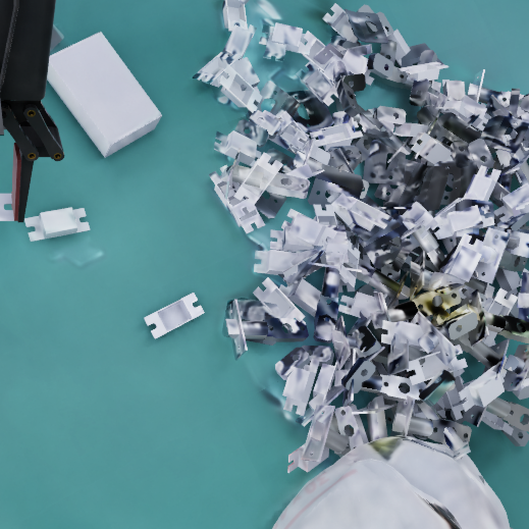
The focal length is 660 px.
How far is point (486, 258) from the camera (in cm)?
74.4
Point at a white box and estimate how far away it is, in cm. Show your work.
Location: (115, 103)
Opposite edges: (67, 47), (135, 139)
Apparent size = √((135 - 67)² + (139 - 47)²) = 114 px
True size ≈ 11.5 cm
Depth = focal length × true size / apparent size = 660 × 11.5 / 114 = 66.6 cm
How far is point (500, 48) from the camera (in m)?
0.98
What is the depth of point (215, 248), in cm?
74.1
